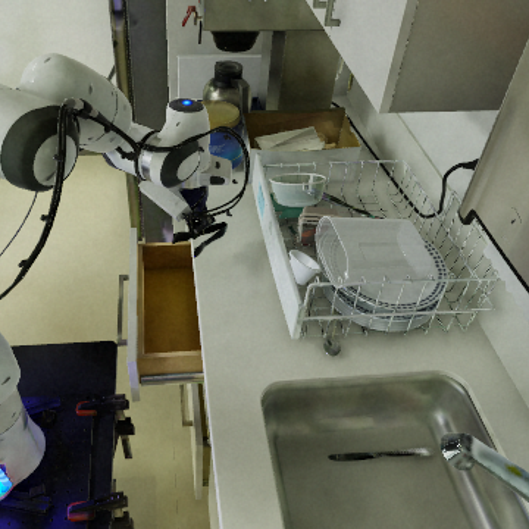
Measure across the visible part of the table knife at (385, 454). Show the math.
Real size ≈ 22.4 cm
Edge pixels: (329, 458), (434, 451)
Size in the image = √((434 - 329)² + (458 - 451)²) = 105 px
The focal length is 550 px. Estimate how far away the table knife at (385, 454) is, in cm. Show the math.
Depth = focal length · real size / size in the image = 550 · 22.4 / 105 = 117.3 cm
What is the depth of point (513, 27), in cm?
87.6
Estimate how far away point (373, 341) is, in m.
1.191
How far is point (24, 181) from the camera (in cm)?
66.5
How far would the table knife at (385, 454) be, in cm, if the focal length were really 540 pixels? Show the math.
Depth = focal length · real size / size in the image = 540 · 22.4 / 105 = 115.2 cm
